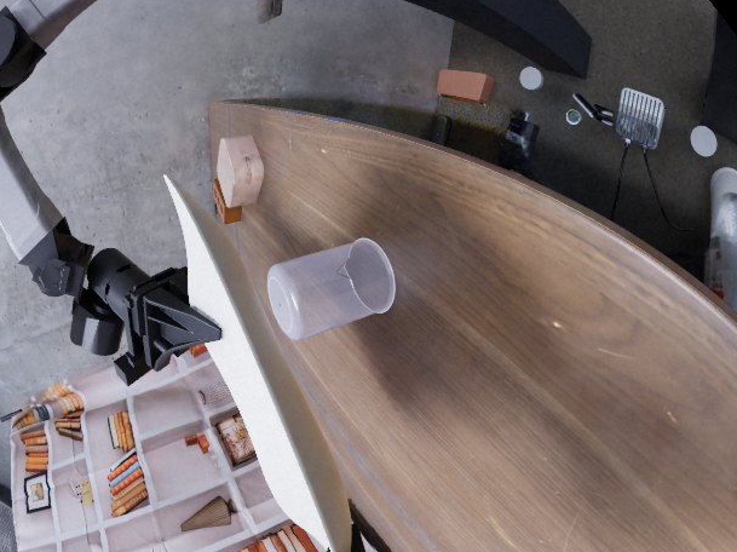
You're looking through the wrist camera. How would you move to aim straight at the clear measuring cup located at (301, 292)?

left: 0.036 m, up: 0.071 m

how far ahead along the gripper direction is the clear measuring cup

around 0.156 m

